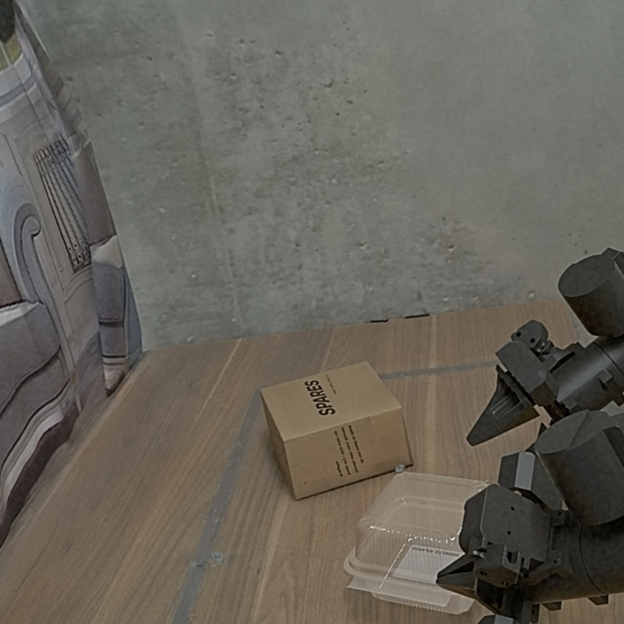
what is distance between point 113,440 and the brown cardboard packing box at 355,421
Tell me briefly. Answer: Around 0.43 meters.
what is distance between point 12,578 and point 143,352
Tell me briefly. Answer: Around 0.63 meters.
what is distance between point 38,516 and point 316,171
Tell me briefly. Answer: Around 0.69 meters.
